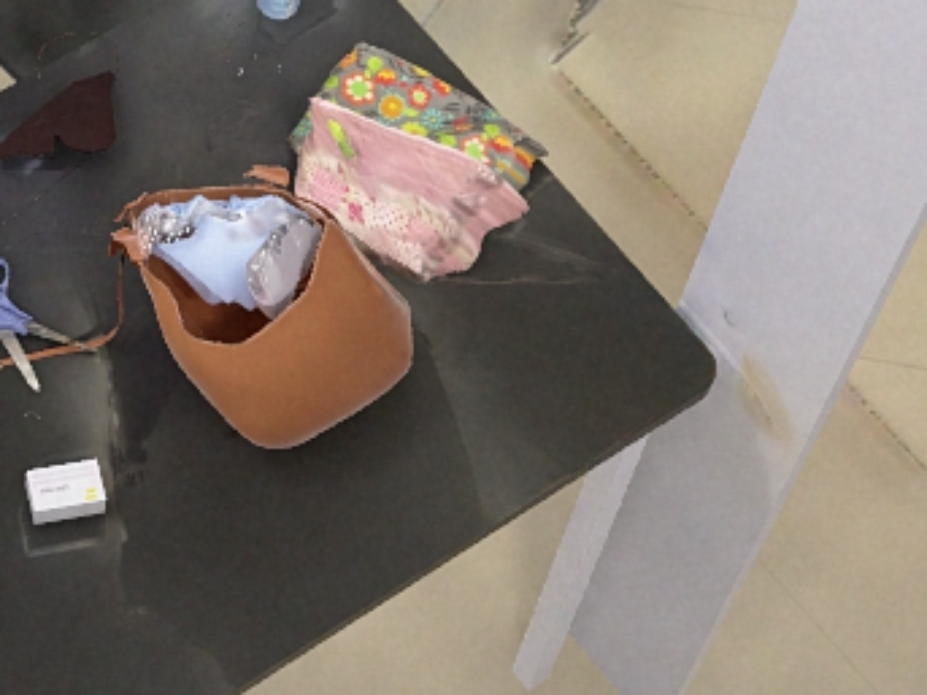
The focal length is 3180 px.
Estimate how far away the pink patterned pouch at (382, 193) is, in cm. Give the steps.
Physical size ≈ 24.0 cm
Endpoints: (297, 161), (486, 233)
Apparent size = √((486 − 297)² + (233 − 161)²) = 202 px
Distance = focal length × physical size ÷ apparent size = 3180 × 24.0 ÷ 202 = 377.8 cm
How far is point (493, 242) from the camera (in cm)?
383.3
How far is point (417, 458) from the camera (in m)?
3.68
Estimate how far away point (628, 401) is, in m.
3.73
